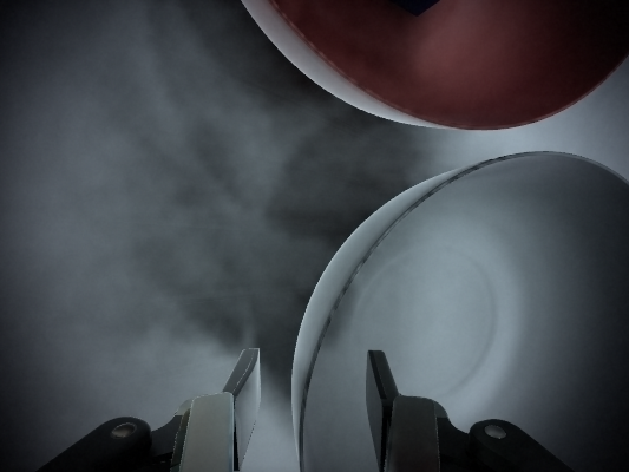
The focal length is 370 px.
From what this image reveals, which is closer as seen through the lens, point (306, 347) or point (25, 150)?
point (306, 347)

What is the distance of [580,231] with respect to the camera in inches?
6.73

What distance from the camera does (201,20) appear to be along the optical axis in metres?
0.15

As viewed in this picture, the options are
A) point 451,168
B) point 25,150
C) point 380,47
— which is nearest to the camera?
point 25,150

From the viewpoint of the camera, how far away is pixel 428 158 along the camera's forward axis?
7.29 inches

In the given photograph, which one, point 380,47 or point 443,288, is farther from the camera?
point 443,288

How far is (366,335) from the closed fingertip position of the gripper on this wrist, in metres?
0.04

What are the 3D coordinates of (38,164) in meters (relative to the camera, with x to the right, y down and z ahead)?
(-0.099, -0.026, 0.137)

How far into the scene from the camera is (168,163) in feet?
0.49

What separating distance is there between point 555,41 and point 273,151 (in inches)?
4.95

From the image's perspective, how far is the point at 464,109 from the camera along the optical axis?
14.7 cm

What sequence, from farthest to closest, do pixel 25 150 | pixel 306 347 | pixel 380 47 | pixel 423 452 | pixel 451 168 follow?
pixel 451 168 → pixel 380 47 → pixel 25 150 → pixel 306 347 → pixel 423 452

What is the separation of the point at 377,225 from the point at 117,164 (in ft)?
0.33

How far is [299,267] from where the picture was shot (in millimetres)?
173

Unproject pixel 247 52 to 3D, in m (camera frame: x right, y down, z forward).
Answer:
(-0.027, -0.075, 0.153)

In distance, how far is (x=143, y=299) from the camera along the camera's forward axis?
15.5 centimetres

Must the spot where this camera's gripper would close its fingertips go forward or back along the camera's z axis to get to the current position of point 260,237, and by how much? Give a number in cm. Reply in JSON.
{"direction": "forward", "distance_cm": 1.9}

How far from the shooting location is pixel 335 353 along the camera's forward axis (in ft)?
0.58

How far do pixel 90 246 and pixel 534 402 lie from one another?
0.748ft

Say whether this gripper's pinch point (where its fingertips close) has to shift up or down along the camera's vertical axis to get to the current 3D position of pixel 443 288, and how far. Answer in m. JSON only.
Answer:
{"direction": "up", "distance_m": 0.025}

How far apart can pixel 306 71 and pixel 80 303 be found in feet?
0.40

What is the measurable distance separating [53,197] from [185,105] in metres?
0.06

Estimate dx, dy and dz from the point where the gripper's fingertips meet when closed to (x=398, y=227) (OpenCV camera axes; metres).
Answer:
(0.039, -0.056, 0.027)

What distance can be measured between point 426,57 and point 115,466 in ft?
0.61

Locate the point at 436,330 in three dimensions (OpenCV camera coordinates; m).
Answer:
(0.064, 0.050, 0.195)

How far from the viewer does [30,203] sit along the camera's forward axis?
13.8cm
